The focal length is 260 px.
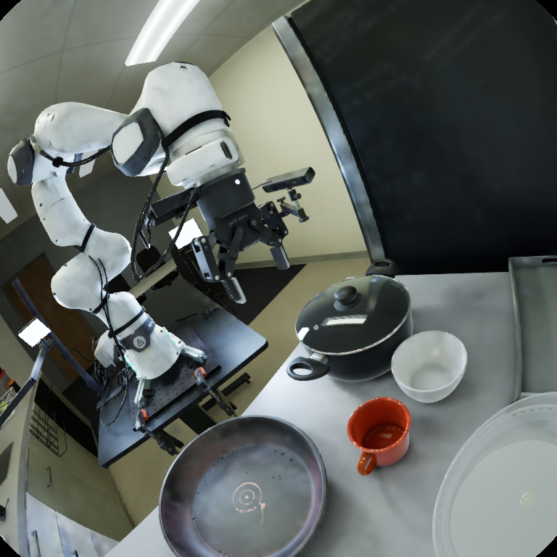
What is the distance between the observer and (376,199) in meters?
0.707

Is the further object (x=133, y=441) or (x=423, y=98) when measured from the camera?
(x=133, y=441)

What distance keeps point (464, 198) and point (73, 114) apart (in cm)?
89.1

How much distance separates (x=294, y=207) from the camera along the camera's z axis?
2.580ft

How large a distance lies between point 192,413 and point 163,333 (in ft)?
0.815

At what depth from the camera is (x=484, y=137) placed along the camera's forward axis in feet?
1.373

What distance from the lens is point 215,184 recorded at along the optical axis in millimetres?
289

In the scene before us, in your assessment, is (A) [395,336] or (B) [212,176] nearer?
(B) [212,176]

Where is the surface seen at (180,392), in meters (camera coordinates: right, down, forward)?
(-0.249, 0.292, 0.593)

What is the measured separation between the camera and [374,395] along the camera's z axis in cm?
43.3

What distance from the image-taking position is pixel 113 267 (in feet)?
1.880

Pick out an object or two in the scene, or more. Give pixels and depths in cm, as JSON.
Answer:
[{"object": "red mug", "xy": [369, 431], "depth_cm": 36.8}, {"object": "glass pot lid", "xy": [376, 304], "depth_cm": 46.7}, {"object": "dark frying pan", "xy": [280, 492], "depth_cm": 32.7}, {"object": "white container", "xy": [422, 370], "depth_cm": 41.9}, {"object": "black pot", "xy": [381, 363], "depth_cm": 43.2}]

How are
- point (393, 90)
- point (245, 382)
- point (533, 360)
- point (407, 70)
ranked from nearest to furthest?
1. point (533, 360)
2. point (407, 70)
3. point (393, 90)
4. point (245, 382)

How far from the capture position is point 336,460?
0.350 metres

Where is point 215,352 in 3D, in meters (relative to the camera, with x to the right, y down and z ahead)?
(-0.180, 0.212, 0.717)

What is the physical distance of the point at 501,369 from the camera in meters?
0.325

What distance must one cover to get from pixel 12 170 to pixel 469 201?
3.612 feet

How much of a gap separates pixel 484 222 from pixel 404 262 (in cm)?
29.6
